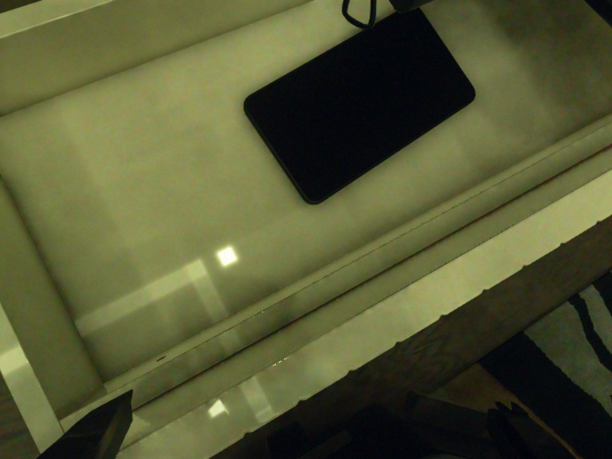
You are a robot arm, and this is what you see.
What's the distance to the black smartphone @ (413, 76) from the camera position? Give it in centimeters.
28.9 centimeters.
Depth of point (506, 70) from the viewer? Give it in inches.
12.3 inches.
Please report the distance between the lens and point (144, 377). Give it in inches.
7.3 inches.
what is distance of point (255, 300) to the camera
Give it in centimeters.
25.9 centimeters.
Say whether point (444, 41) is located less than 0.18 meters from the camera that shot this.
No.
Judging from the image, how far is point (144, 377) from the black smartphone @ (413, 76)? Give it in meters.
0.256 meters.
